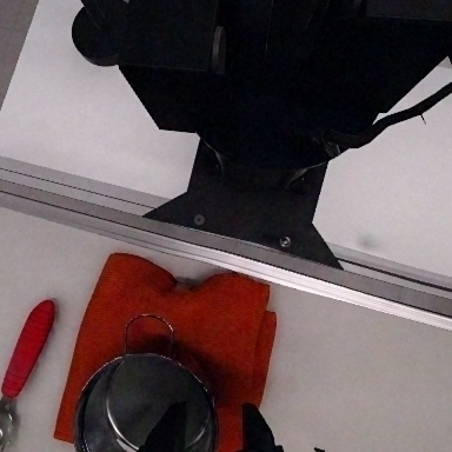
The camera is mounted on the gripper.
**Question:** How far in front of the end effector tip, along its axis, is point (266, 330)? No need to be exact.
**Answer:** 0.02 meters

**Question:** Checking alignment with point (266, 330): does the arm go left or right?
**Answer:** right

**Question:** I'm the arm. In my wrist camera, how far is point (266, 330) above or below where I'm pointing? No need to be exact.
**Answer:** up 0.05 meters

**Question:** how far ahead along the gripper direction is point (320, 414)
No need to be exact.
**Answer:** 0.03 meters

